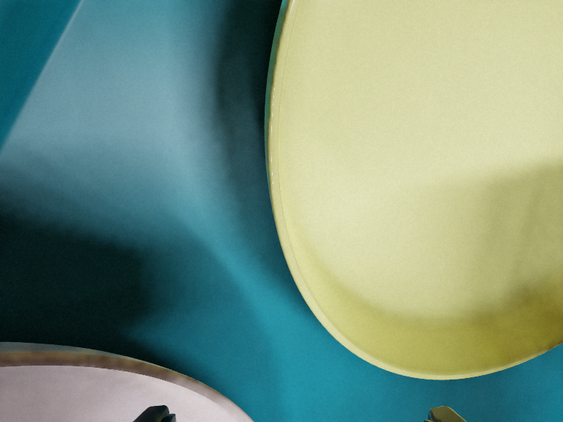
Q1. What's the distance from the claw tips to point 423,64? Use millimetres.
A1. Looks like 98 mm.

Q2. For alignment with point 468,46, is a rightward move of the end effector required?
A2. yes

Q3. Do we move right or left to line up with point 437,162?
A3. Looks like right.

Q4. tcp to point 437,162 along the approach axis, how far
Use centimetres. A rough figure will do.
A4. 8 cm forward.

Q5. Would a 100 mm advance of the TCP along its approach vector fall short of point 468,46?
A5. no

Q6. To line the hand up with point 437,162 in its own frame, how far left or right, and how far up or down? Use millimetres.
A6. It's 44 mm right and 20 mm up in the gripper's frame.

